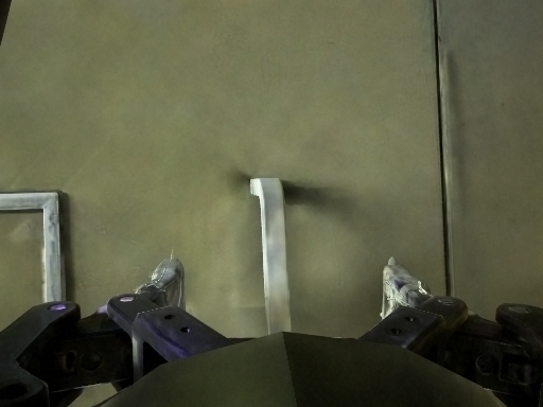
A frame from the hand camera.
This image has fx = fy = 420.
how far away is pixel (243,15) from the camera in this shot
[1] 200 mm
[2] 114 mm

1

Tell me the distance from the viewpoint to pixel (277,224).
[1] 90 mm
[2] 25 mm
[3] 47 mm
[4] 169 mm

4

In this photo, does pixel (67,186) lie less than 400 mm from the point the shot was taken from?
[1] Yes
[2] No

1

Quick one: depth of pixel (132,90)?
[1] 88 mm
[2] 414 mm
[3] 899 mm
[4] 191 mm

4

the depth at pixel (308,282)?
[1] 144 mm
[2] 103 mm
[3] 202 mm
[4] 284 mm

3

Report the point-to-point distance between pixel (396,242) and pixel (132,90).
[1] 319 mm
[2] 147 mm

2

